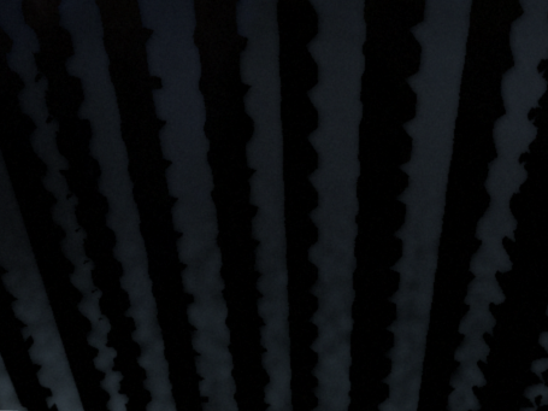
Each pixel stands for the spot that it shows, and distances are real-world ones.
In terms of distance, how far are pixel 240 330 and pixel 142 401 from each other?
196mm

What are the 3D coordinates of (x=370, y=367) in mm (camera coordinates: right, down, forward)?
(123, 201, 401)

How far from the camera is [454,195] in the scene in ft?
1.042

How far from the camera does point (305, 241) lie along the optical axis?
354 mm

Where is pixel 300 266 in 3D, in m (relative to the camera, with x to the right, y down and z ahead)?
(0.033, 0.069, 0.365)

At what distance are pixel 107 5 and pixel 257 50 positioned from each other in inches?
5.53

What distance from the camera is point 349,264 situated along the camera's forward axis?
357 mm

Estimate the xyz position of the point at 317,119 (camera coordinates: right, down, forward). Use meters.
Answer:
(0.044, -0.083, 0.309)

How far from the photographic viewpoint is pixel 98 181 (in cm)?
35.9

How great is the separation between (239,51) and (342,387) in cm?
41.4

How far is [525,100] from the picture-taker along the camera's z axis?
0.923 feet

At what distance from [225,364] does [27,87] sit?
384 mm

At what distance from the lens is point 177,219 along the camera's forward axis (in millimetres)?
363

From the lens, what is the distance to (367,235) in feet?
1.125

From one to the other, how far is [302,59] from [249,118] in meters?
0.073

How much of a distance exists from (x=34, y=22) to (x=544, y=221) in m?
0.531

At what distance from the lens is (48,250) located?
0.397 meters

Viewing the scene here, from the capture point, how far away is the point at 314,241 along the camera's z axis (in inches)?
13.88
